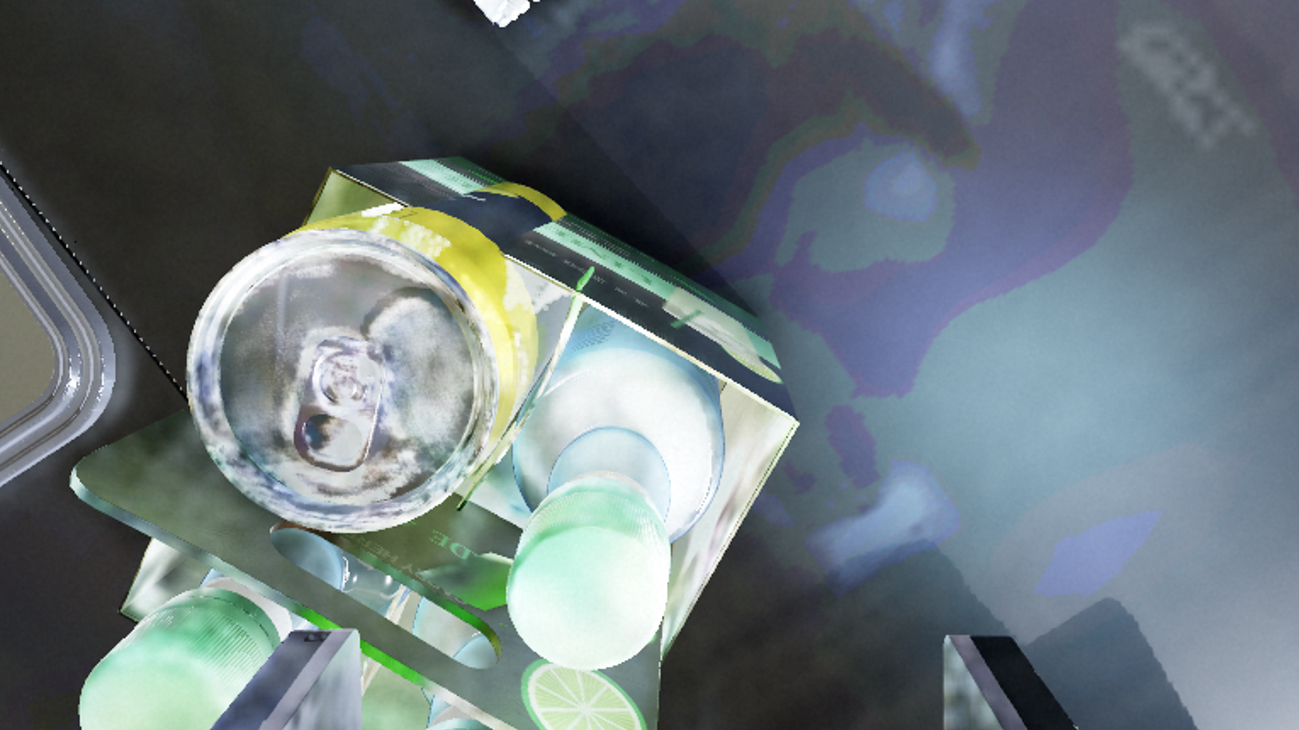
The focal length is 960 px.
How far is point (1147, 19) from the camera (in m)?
0.300
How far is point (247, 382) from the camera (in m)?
0.169
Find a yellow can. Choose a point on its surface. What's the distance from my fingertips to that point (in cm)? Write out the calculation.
Where the fingertips would meet: pixel (653, 682), depth ≈ 12.1 cm
Yellow can: pixel (384, 413), depth ≈ 16.9 cm
Forward = object depth - fingertip depth = 16.9 - 12.1 = 4.8 cm
Right of the fingertips ≈ -4.9 cm
Down from the fingertips ≈ -2.6 cm
Total distance = √(forward² + right² + down²) = √(4.8² + (-4.9)² + (-2.6)²) = 7.3 cm
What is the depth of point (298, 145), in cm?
30.7
